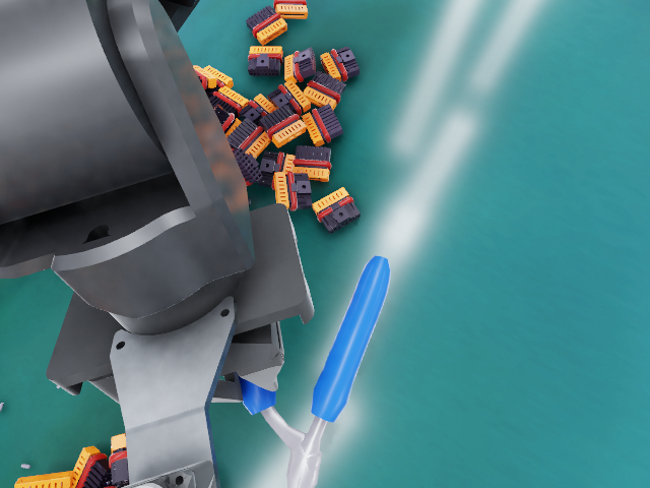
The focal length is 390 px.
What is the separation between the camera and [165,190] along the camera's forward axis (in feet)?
0.404

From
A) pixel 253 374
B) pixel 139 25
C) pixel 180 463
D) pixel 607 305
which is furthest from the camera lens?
pixel 607 305

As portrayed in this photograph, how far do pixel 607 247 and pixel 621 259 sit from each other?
0.045 ft

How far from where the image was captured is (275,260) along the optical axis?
16.2 centimetres

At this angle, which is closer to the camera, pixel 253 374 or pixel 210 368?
pixel 210 368

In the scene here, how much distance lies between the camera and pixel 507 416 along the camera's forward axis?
297mm

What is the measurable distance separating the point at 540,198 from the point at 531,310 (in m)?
0.103

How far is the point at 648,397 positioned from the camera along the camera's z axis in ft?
0.967

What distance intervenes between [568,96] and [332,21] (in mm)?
255

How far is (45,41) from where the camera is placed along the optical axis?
0.083 meters

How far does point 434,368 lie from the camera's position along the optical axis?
0.311 metres

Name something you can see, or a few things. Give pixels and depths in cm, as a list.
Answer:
- loose connector (300, 70): 38.6 cm

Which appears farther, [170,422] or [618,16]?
[618,16]

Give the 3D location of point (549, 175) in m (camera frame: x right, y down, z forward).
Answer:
(0.205, -0.063, 0.356)

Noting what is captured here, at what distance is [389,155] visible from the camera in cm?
37.3

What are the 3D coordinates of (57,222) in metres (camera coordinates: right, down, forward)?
(-0.084, -0.007, 0.123)

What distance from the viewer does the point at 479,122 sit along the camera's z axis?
0.378 meters

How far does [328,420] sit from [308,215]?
0.190 meters
